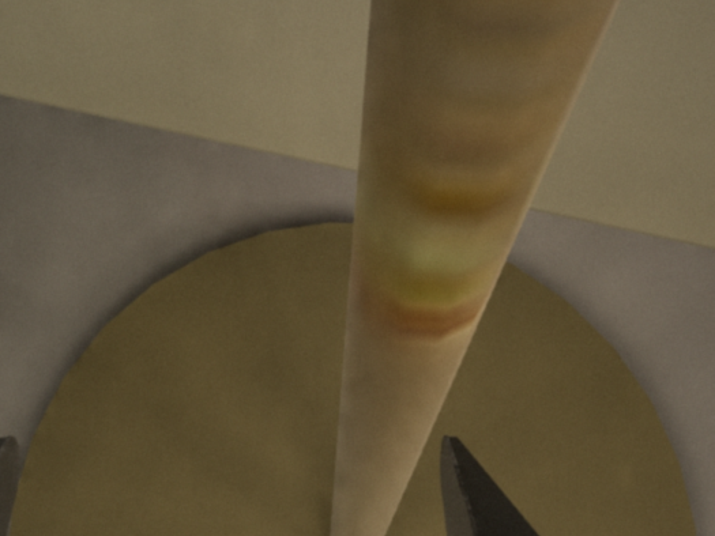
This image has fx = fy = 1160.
Does pixel (x=531, y=19) fall at a range of less than 0.1 m from the camera? -> yes
For this image, determine the depth of pixel (x=259, y=335). -> 0.485 m
Please report the distance between the lens and pixel (x=123, y=324). -> 0.485 m
Please verify whether the lens is less than 0.2 m from pixel (x=106, y=437). -> no
Report the depth value at pixel (x=222, y=119). -> 0.395 m
Between pixel (x=285, y=67) and pixel (x=40, y=528), which is further from where the shot was taken? -> pixel (x=40, y=528)
How far off is pixel (x=285, y=67) from pixel (x=40, y=528)? -> 0.226 m
